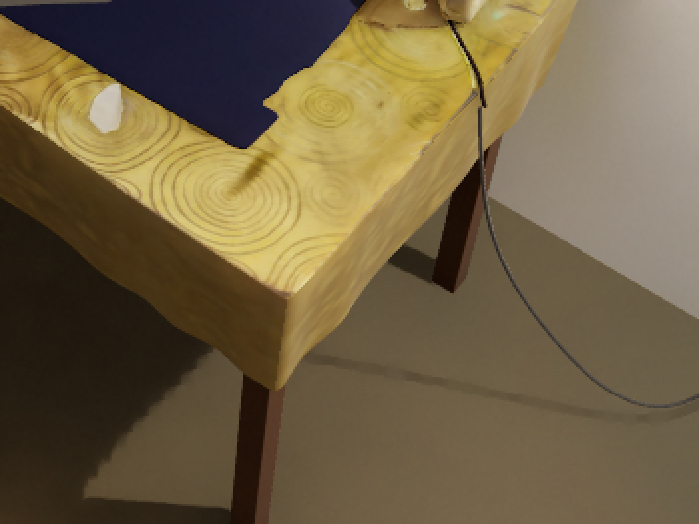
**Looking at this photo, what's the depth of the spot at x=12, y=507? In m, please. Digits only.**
2.83

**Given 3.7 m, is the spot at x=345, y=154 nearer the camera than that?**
Yes.

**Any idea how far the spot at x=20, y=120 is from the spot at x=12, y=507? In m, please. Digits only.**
0.80

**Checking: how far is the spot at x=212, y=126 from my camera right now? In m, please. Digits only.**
2.28

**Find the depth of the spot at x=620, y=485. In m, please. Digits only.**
2.96

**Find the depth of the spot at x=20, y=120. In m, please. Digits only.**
2.26

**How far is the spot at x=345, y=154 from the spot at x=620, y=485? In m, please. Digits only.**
0.94

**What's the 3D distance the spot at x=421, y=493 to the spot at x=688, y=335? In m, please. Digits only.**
0.56

